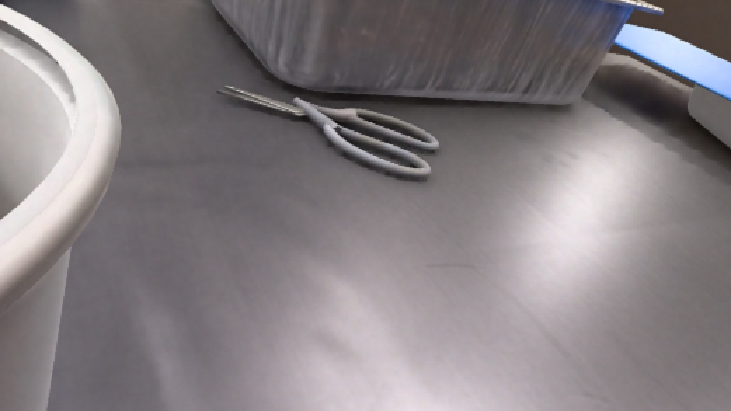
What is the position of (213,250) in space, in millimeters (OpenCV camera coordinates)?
(-85, 25, 303)

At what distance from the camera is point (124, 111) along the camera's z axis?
40.2 cm

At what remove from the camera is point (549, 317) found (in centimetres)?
33.5

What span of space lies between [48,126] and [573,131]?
1.986ft

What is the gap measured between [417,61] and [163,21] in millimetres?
281

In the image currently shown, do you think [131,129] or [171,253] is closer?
[171,253]

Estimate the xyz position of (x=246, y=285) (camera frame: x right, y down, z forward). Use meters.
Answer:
(-0.063, 0.042, 0.288)

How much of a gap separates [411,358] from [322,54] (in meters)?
0.314

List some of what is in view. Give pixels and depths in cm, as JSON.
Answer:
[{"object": "rectangular steel basin", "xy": [392, 7], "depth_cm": 49.0}]

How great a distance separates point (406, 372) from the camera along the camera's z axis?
268 mm

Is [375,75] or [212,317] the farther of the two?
[375,75]

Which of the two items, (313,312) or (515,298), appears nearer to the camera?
(313,312)

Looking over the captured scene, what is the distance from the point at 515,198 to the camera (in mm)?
460

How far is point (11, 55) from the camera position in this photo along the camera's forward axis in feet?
0.612

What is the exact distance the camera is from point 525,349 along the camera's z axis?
0.305 metres

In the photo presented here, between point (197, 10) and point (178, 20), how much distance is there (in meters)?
0.055

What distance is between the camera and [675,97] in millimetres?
1003

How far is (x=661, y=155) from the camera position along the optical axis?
67.8cm
